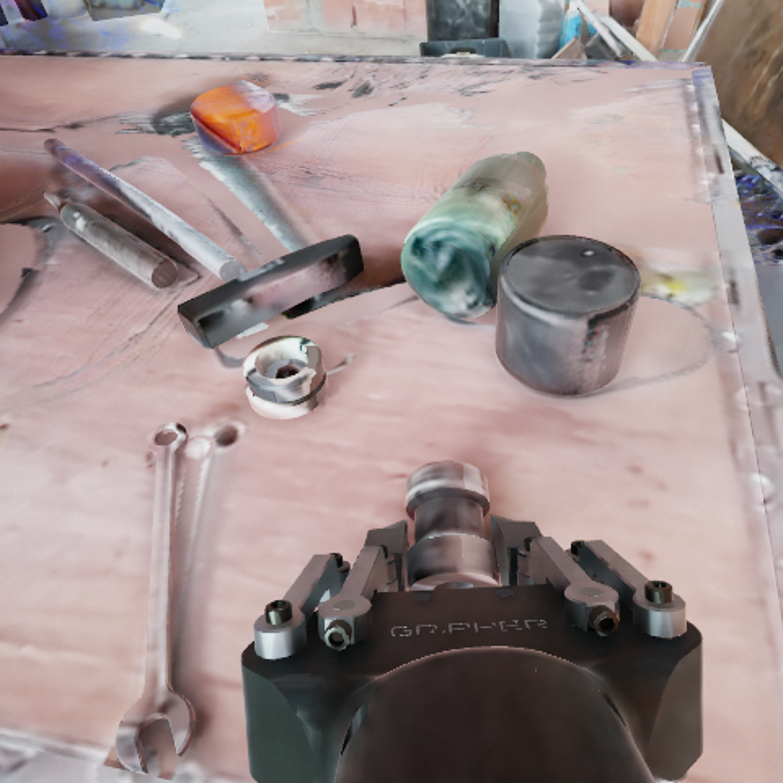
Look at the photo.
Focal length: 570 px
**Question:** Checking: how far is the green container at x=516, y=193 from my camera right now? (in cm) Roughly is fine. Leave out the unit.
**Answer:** 32

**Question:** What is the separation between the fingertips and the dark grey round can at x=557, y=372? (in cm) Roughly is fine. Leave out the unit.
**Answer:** 9

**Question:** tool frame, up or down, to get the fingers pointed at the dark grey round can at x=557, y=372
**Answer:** up

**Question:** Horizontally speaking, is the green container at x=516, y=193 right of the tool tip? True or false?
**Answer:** True

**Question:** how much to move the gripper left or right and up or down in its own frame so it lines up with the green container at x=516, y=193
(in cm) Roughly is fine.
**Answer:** right: 4, up: 16

